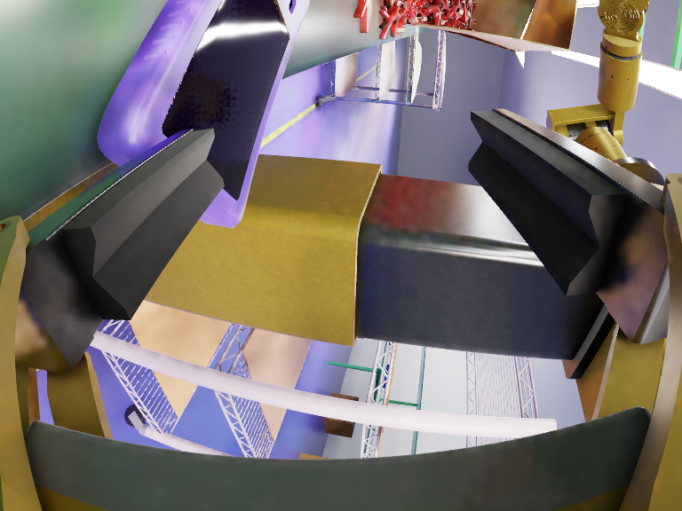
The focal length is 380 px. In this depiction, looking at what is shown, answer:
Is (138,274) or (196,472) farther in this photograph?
(138,274)

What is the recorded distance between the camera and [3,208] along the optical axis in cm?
8.5

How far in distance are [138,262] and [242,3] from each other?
0.16m

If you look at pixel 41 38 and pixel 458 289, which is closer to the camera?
pixel 41 38

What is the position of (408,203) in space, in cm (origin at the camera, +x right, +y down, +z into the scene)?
(6.6, -5.1, 36.1)

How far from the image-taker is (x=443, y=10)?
38.20 inches

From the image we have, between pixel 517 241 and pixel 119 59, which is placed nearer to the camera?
pixel 119 59

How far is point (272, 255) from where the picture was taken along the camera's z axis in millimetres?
346

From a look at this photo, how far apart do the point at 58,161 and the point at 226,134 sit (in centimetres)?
9.2

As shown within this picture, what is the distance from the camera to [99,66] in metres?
0.11

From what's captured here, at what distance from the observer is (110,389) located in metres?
0.94

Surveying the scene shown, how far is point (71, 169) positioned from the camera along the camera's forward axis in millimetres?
113

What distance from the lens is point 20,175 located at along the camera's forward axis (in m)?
0.09

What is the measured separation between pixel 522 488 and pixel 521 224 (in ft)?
0.23

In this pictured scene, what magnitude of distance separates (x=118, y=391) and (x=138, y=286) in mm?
1187

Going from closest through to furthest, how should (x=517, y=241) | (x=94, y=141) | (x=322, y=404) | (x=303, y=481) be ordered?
(x=303, y=481) → (x=94, y=141) → (x=517, y=241) → (x=322, y=404)

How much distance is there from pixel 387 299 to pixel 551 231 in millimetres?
291

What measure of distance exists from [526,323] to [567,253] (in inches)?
12.37

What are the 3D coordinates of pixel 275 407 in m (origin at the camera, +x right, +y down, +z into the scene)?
(-0.182, 0.418, 0.968)

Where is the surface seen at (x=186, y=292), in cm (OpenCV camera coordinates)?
(-17.9, 4.3, 40.8)

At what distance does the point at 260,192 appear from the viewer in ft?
1.17

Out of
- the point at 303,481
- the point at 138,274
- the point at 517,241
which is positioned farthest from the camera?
the point at 517,241

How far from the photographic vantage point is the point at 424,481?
0.02 m
